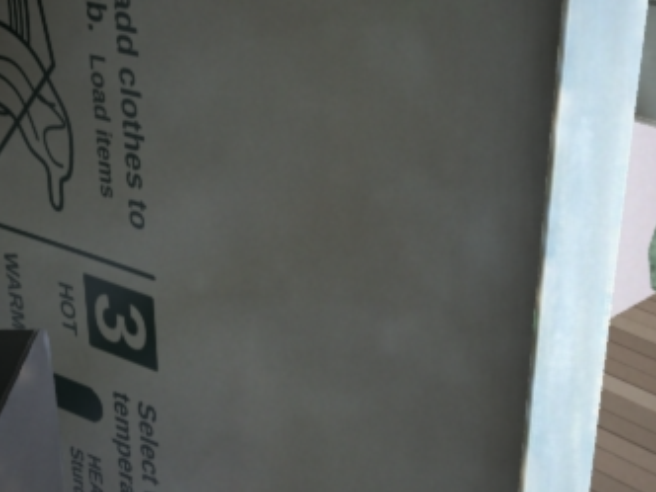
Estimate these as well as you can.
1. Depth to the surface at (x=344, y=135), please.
roughly 19.6 cm
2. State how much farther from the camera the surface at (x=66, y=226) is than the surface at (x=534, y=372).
roughly 8.2 cm
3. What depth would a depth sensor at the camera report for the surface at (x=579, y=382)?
roughly 17.3 cm
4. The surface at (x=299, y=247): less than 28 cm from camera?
yep
